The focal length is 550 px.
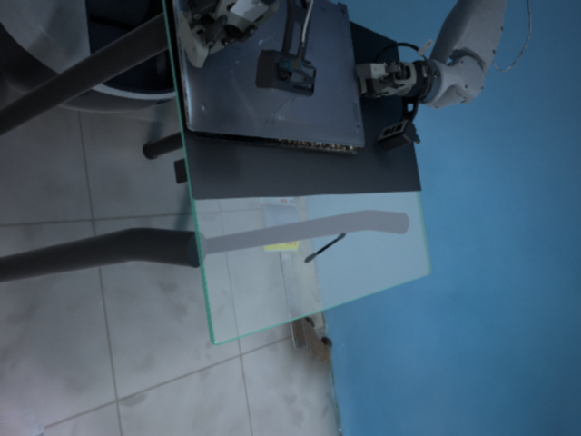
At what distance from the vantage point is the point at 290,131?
758 mm

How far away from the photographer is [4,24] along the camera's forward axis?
39.33 inches

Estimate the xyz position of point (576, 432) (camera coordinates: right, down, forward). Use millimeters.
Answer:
(823, 617, 1568)

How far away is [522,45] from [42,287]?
1.442 meters

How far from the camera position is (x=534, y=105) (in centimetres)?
157.3

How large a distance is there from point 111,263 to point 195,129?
222mm

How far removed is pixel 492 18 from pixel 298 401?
1377 mm

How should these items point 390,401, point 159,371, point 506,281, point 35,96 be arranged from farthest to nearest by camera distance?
1. point 390,401
2. point 506,281
3. point 159,371
4. point 35,96

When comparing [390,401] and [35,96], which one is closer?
[35,96]

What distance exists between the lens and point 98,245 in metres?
0.711

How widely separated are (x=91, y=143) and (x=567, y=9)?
4.383ft

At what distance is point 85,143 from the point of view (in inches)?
54.65

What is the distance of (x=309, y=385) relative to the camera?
1.948 metres

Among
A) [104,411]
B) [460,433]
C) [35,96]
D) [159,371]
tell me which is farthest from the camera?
[460,433]

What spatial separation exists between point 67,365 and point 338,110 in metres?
0.885

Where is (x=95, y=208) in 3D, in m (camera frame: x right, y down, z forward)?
(-0.494, -0.024, 1.383)

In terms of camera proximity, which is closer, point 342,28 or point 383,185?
point 342,28

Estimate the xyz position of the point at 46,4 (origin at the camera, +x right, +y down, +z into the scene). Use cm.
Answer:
(-44.1, -38.6, 98.8)

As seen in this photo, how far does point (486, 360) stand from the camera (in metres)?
1.712

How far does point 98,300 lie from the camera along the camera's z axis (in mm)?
1352

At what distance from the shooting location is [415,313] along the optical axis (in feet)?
6.064

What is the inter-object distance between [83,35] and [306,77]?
0.665 meters

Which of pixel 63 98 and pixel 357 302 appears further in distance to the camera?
pixel 357 302
